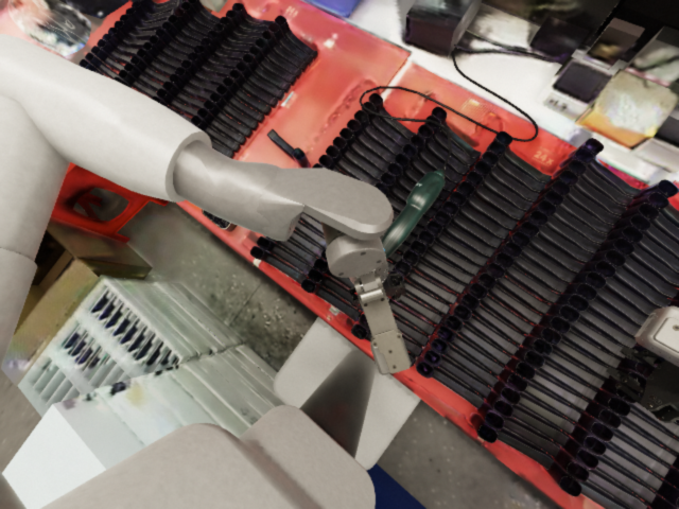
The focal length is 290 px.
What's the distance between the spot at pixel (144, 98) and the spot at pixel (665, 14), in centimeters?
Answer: 91.8 centimeters.
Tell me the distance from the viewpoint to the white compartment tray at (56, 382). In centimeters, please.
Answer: 110.0 centimeters.
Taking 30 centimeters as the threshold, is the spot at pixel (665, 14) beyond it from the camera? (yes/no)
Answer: Yes.
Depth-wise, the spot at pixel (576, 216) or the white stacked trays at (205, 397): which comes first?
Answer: The spot at pixel (576, 216).
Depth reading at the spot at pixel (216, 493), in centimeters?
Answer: 19.4 centimeters.
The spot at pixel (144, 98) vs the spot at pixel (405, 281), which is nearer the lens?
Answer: The spot at pixel (144, 98).
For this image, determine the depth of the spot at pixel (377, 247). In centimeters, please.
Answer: 26.5 centimeters.
